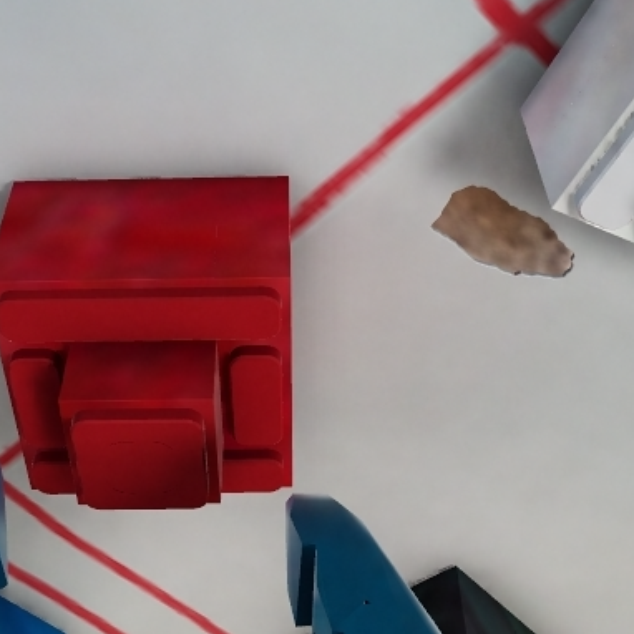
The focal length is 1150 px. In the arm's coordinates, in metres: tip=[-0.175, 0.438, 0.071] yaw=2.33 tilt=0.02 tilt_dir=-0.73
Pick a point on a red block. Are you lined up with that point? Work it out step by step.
Red block: pixel (163, 281)
Going straight down, the gripper lands at: (148, 402)
Offset right in the image: about 0.002 m
Offset up in the image: about 0.008 m
Image right, in the arm's axes = (cos(yaw), sin(yaw)) = (cos(2.33), sin(2.33)) = (-0.688, 0.725)
Image up, in the arm's axes = (-sin(yaw), cos(yaw)) = (-0.725, -0.688)
Move = offset right * image right + offset up * image up = 0.002 * (-0.688, 0.725) + 0.008 * (-0.725, -0.688) = (-0.007, -0.004) m
Target = tip + move = (-0.175, 0.438) + (-0.007, -0.004) = (-0.182, 0.434) m
Length of the move = sqrt((-0.007)^2 + (-0.004)^2) = 0.008 m
Lined up (within 0.02 m)? 0.008 < 0.02, so yes
